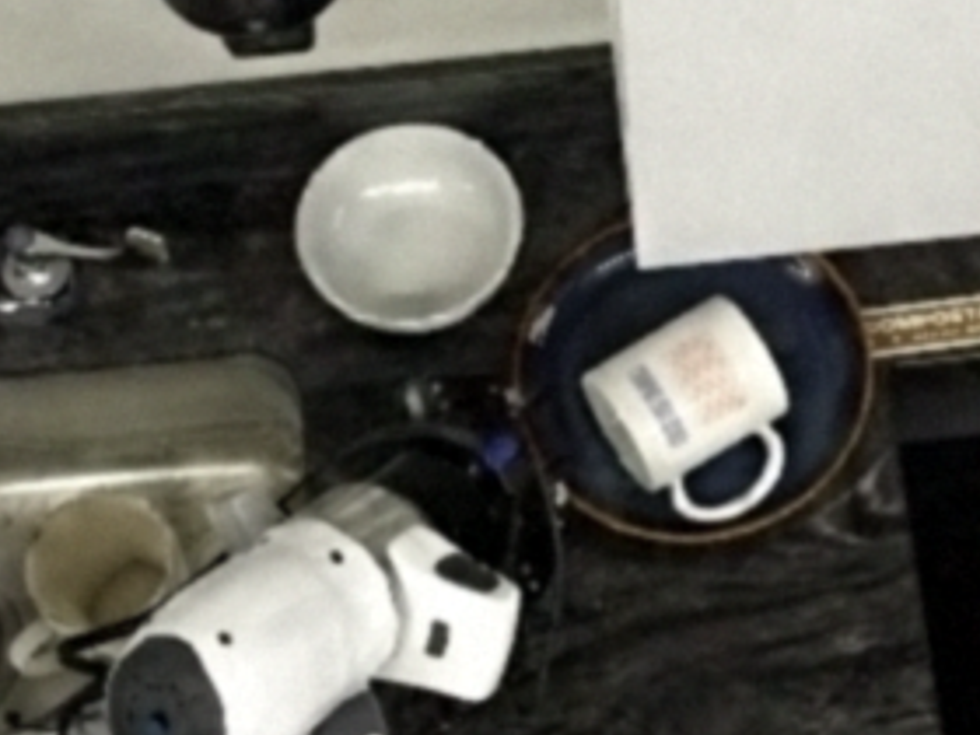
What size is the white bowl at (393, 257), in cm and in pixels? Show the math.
Real size ≈ 13.7 cm
Opposite edges: (332, 302), (488, 147)
Size in the image = √((488 - 332)² + (302 - 147)²) = 220 px
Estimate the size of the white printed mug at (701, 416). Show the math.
Real size ≈ 11.9 cm
Opposite edges: (651, 334), (753, 503)
Size in the image = √((753 - 651)² + (503 - 334)²) = 197 px
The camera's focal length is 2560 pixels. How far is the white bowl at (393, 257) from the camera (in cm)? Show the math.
Depth = focal length × real size / size in the image = 2560 × 13.7 / 220 = 159.4 cm
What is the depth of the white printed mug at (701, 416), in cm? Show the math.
Depth = focal length × real size / size in the image = 2560 × 11.9 / 197 = 154.6 cm
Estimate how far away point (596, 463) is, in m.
1.561
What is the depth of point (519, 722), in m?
1.496
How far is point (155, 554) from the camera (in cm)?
167.2
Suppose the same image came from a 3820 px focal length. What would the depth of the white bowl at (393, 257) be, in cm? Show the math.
Depth = focal length × real size / size in the image = 3820 × 13.7 / 220 = 237.9 cm
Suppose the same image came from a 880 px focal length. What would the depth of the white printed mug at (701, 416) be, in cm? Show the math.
Depth = focal length × real size / size in the image = 880 × 11.9 / 197 = 53.2 cm
